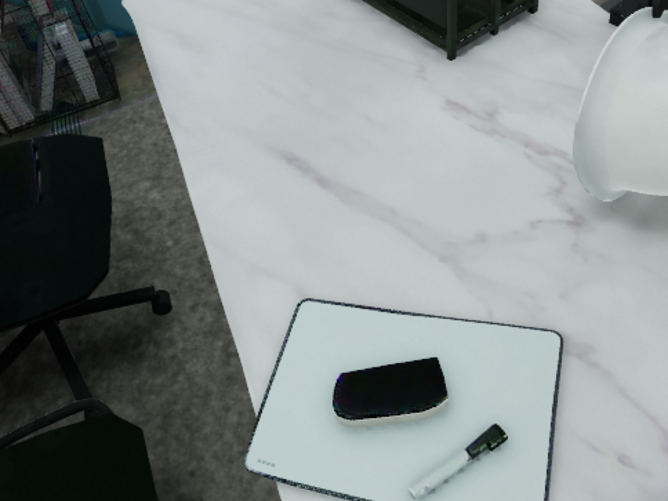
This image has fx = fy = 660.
Q1. Is the distance from the camera to point (13, 336) smaller than the distance from the camera to point (312, 414)?
A1. no

Q2. If I drew a straight line from point (443, 323) to the whiteboard near (380, 476), how long would it be? (in inches)
A2. 7.5

Q3. Give me the difference in range between point (509, 120) and the whiteboard near (380, 476), the first being farther. (in inches)
A3. 11.9

